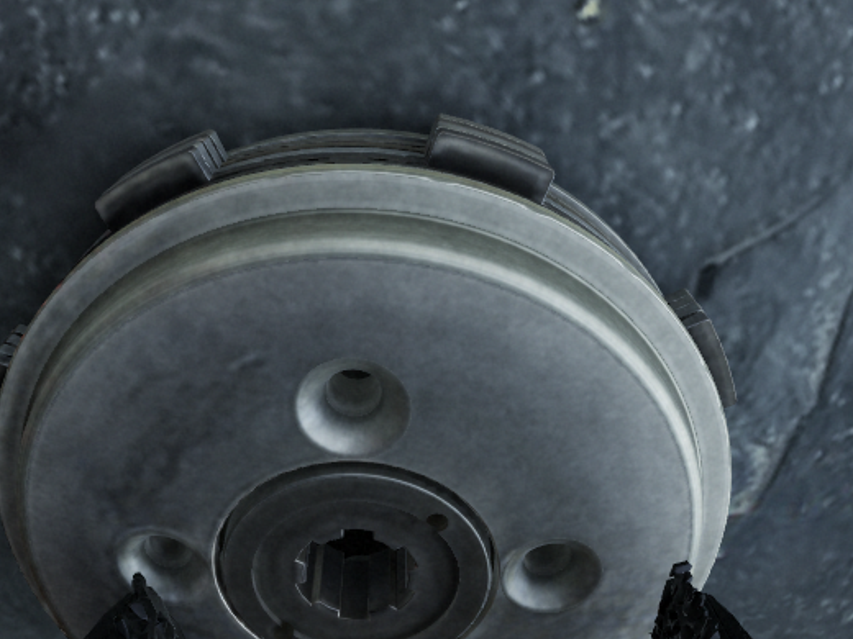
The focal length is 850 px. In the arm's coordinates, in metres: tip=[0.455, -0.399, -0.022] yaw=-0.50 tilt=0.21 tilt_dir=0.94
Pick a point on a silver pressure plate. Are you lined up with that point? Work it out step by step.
Silver pressure plate: at (115, 407)
Spot straight below the gripper: (417, 571)
Gap right in the picture ≈ -0.038 m
Gap up in the picture ≈ 0.027 m
Picture right, in the arm's axes = (cos(yaw), sin(yaw)) = (cos(-0.50), sin(-0.50)) = (0.878, -0.479)
Picture up, in the arm's axes = (-sin(yaw), cos(yaw)) = (0.479, 0.878)
Move = gap right × picture right + gap up × picture up = -0.038 × (0.878, -0.479) + 0.027 × (0.479, 0.878) = (-0.020, 0.042) m
New position = tip + move = (0.455, -0.399) + (-0.020, 0.042) = (0.435, -0.357) m
Length of the move = √((-0.020)² + 0.042²) = 0.047 m
Lined up (within 0.02 m)? 0.047 ≥ 0.02, so no
